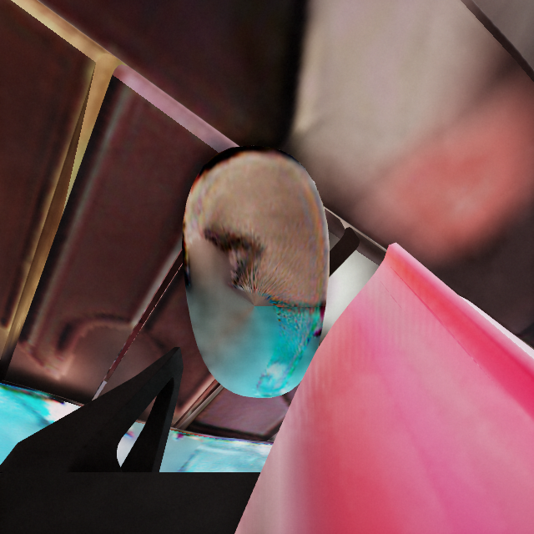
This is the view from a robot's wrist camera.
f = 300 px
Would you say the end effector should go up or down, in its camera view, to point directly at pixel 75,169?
up
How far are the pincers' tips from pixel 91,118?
125 mm
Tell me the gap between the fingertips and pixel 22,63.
148 mm
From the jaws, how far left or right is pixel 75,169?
76 mm to the left
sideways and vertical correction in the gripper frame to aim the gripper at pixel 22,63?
80 mm to the left and 124 mm up
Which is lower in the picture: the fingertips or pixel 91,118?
the fingertips
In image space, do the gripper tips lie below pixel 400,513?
no
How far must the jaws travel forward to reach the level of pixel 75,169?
17 mm
